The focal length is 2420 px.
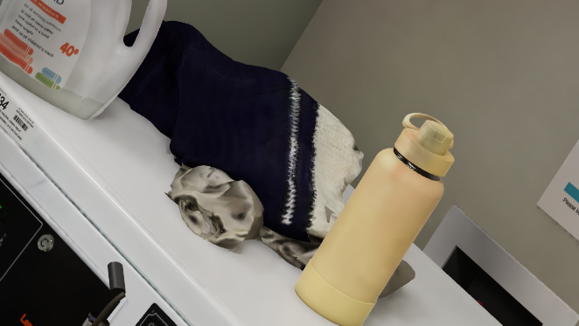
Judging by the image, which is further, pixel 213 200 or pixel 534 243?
pixel 534 243

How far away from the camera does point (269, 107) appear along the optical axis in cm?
301.5

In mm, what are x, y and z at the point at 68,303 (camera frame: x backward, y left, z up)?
(-2770, 253, -161)

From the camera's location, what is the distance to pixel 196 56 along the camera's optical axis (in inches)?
120.55

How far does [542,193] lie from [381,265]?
598 mm

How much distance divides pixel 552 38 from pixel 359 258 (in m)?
0.705

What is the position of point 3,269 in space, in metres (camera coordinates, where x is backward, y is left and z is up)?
(-2.840, 0.336, -0.125)

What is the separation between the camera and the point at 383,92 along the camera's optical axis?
3.558m

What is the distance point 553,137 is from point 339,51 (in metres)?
0.415

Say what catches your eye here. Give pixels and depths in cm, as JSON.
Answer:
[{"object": "grey cloth", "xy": [233, 204], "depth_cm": 287.8}, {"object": "yellow water bottle", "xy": [363, 269], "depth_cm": 281.0}, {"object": "black control panel", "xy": [24, 273], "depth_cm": 282.0}]

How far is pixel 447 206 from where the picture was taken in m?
3.453

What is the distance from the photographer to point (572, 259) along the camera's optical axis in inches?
130.20

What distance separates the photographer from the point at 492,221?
133.85 inches

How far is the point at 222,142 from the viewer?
2999mm

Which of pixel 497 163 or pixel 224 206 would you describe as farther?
pixel 497 163

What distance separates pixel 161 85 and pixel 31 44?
241 millimetres

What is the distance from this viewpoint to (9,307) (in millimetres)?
2817

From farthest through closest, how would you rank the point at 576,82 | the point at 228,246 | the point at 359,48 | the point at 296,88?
the point at 359,48 > the point at 576,82 > the point at 296,88 > the point at 228,246
